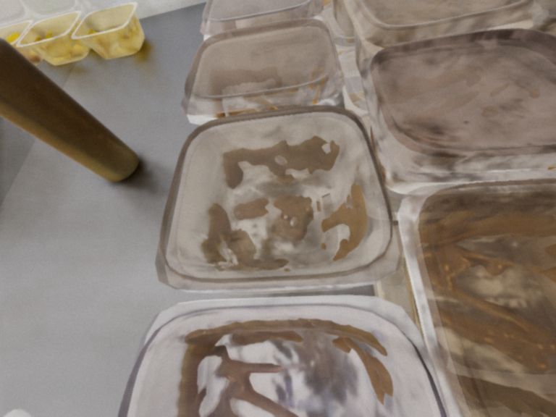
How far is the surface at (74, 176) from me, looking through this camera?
Around 31.0 cm
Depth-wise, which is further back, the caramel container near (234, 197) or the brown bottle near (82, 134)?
The brown bottle
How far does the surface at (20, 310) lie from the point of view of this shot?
Around 22.9 cm
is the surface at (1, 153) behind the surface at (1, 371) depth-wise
Yes
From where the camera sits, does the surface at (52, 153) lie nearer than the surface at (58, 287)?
No
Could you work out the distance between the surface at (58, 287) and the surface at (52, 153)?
Around 24.8 cm
